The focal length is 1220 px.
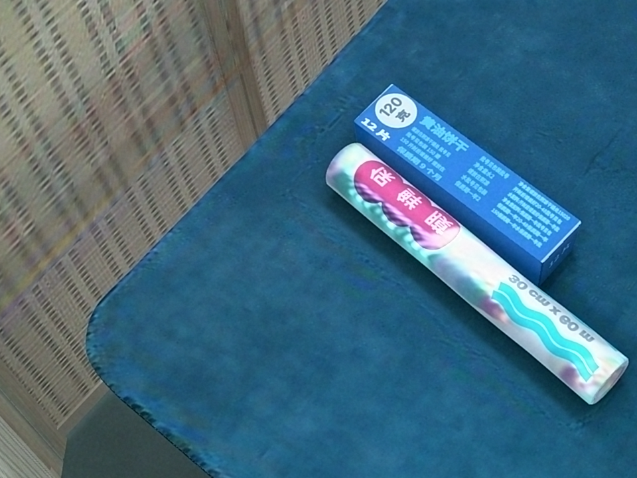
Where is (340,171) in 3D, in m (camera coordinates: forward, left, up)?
(1.040, -0.019, 0.058)

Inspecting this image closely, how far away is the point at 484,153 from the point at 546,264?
0.111 metres

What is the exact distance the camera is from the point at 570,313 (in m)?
0.964

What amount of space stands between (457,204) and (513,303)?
0.104 meters

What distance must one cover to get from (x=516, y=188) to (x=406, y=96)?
133mm

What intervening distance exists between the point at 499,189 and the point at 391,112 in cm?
12.1

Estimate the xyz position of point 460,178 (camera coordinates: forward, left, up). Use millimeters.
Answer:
(1016, -119, 50)

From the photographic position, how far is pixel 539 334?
95.0cm

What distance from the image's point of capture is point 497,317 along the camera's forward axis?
38.18 inches

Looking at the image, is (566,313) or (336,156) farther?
(336,156)

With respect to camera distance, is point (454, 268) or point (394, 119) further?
point (394, 119)

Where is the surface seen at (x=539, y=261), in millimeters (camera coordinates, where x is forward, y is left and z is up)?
(973, -178, -18)

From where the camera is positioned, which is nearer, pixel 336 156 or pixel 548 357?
pixel 548 357

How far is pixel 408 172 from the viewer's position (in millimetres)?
1044

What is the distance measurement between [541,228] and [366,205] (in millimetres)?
148

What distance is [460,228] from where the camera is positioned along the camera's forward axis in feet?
3.288

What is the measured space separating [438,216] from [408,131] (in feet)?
0.282

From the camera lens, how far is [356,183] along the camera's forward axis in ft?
3.385

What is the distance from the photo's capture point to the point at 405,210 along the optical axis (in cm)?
101.0

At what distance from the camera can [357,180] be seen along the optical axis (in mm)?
1032

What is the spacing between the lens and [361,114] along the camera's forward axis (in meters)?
1.057
